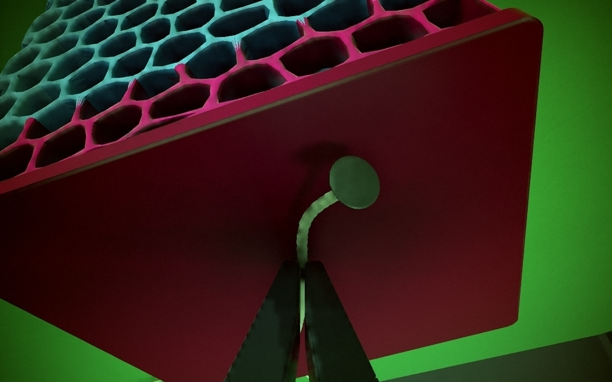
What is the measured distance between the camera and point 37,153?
10.0 centimetres

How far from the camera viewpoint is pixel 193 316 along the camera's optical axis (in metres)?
0.141

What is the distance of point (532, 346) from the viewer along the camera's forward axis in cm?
68.0

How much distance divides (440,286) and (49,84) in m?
0.120

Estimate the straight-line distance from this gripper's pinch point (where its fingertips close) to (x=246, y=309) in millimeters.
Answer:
29

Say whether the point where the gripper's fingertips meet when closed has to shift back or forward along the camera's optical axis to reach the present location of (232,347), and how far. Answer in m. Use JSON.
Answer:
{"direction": "forward", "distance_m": 0.039}

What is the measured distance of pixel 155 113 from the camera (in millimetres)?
99

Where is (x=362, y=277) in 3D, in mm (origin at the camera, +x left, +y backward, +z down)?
(-16, -137, 24)

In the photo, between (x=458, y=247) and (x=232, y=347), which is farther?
(x=232, y=347)

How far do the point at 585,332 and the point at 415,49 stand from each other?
71.8 centimetres

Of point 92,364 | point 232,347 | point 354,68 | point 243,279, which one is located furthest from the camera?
point 92,364

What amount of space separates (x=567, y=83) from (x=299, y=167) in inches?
10.33

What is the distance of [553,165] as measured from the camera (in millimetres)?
360

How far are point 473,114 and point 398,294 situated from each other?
0.237 feet

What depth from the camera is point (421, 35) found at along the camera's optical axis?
0.090 metres

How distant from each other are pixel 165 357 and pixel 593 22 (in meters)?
0.267

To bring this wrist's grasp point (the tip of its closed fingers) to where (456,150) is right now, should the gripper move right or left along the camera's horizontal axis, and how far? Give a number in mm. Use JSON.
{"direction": "right", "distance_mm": 32}

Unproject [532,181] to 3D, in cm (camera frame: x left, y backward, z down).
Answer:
(-17.1, -37.3, -0.7)

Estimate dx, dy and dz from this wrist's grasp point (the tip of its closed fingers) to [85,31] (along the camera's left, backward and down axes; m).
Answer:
(0.061, -0.016, -0.065)

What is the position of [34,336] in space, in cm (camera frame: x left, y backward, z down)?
(25.1, -45.8, 13.5)

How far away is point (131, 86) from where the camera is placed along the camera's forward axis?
0.350ft

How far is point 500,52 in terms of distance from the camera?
0.268 ft

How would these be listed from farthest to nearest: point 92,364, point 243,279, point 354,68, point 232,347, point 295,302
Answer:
1. point 92,364
2. point 232,347
3. point 243,279
4. point 295,302
5. point 354,68

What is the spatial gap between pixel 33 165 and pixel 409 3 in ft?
0.274

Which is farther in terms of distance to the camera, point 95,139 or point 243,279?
point 243,279

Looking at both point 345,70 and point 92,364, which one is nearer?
point 345,70

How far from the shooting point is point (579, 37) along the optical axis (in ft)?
0.890
